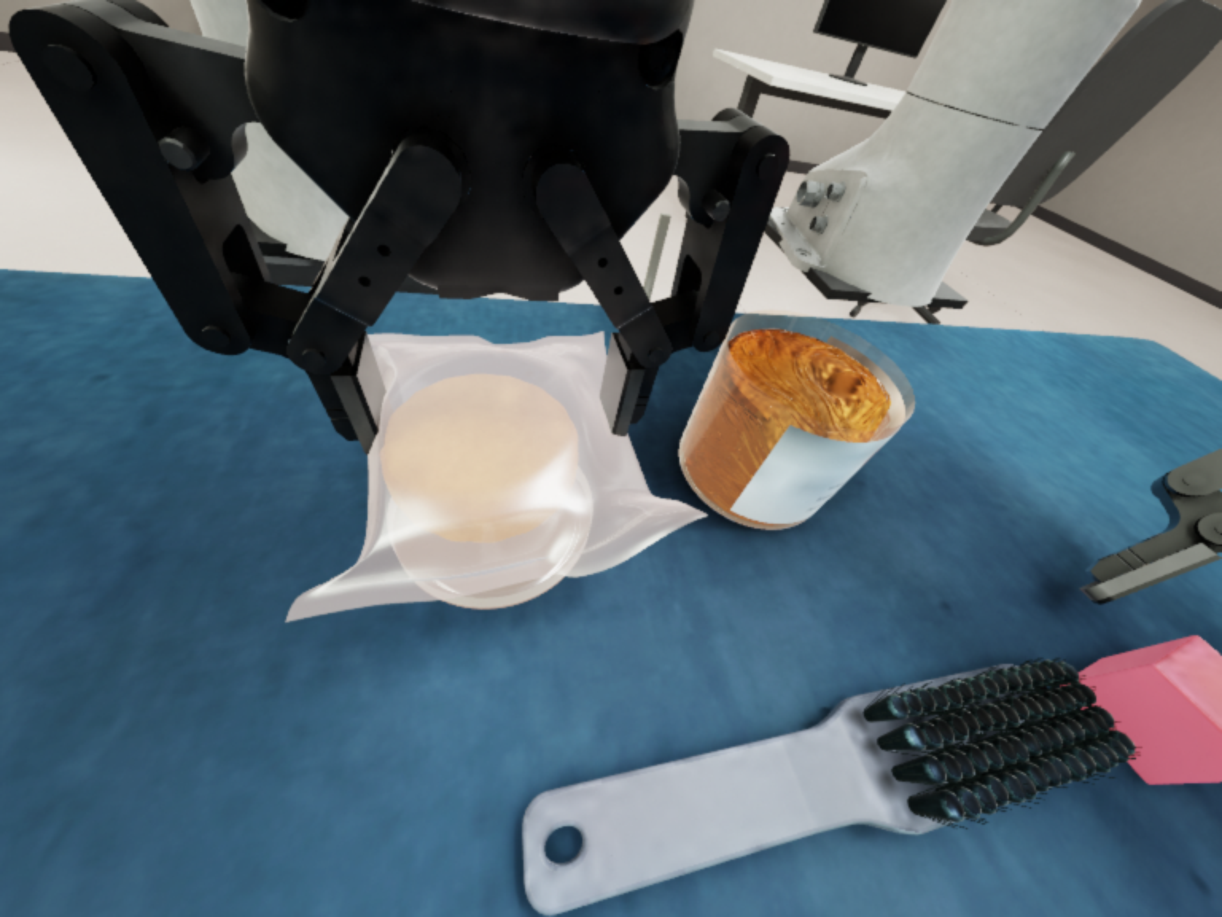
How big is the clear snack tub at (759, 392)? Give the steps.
True size: about 10.8 cm
Edge pixels: (697, 494), (857, 334)
Size in the image = sqrt((857 - 697)^2 + (494 - 334)^2) = 226 px
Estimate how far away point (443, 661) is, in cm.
14.4
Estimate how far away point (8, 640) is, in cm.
12.8
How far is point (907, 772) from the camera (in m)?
0.13
